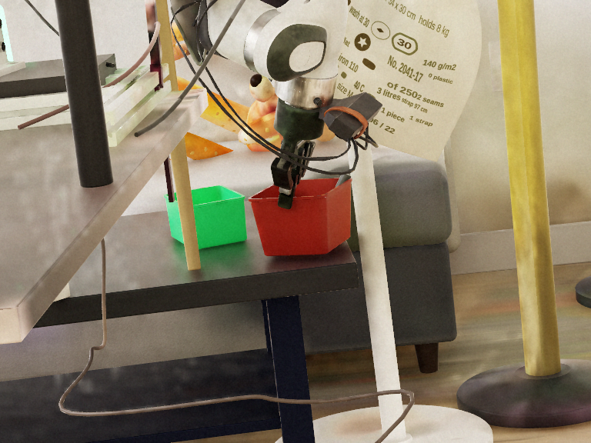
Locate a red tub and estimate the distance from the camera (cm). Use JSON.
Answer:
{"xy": [279, 236], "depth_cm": 275.5}

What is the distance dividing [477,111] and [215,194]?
1.217 metres

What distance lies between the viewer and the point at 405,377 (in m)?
3.454

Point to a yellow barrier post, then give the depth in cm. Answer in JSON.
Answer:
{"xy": [565, 401], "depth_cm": 310.1}

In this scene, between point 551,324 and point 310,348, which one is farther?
point 310,348

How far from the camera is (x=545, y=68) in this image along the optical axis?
13.368ft

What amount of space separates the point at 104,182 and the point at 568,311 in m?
2.232

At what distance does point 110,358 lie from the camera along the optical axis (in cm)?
344.4

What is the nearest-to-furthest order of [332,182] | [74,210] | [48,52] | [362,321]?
[74,210] < [332,182] < [362,321] < [48,52]

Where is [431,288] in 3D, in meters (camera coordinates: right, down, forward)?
(0.256, 0.126, 3.378)

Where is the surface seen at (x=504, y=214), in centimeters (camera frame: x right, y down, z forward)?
(48.5, -1.7, 415.4)

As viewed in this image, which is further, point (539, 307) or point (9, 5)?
point (9, 5)

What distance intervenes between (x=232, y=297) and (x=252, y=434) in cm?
59.7

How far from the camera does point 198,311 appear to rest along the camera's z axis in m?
3.414

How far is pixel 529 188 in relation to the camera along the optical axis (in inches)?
123.33

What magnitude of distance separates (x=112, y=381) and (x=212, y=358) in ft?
0.621

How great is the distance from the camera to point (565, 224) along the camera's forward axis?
4.138 m

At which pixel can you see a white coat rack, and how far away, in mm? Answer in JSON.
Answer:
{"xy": [363, 188], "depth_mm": 2962}

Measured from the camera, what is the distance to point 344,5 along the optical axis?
2574mm

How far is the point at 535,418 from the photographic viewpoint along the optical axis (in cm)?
307.5
